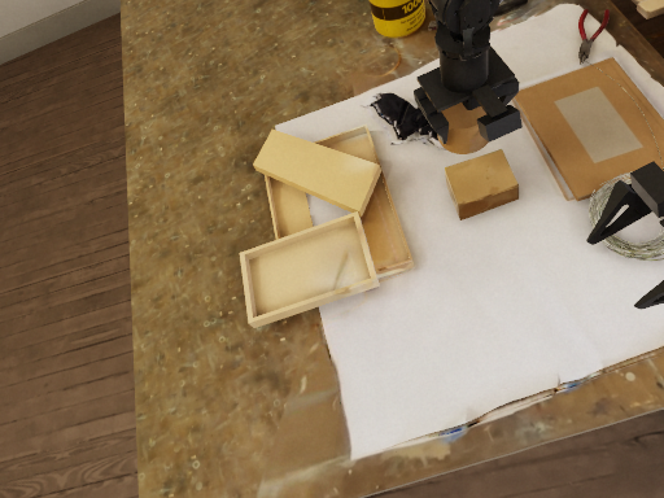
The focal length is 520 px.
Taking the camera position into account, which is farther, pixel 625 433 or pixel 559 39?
pixel 625 433

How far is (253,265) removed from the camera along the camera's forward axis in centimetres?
83.8

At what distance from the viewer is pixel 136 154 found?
42.36 inches

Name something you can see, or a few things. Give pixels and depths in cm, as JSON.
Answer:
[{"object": "long rectangular slab", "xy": [345, 179], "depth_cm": 85.2}, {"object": "red handled needle nose pliers", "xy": [586, 49], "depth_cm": 89.0}, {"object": "brown cardboard block", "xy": [471, 183], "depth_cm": 77.6}]

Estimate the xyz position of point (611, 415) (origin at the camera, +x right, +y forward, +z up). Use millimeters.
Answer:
(337, 627, -201)

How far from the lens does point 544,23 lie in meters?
0.955

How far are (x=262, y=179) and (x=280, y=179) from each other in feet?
0.211

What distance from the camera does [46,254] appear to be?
2.081 metres

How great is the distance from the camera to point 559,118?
835 mm

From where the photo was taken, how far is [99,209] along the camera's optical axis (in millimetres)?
2127

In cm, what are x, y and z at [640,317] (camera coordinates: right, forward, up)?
(39.7, 67.0, -8.8)

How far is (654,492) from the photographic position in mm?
1202

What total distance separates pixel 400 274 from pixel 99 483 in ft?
4.258

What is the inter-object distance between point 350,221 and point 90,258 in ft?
5.028

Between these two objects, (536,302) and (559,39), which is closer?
(536,302)

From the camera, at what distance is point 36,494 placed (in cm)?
159.7

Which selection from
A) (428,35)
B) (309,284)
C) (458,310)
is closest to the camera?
(458,310)

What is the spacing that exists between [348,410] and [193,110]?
712 mm
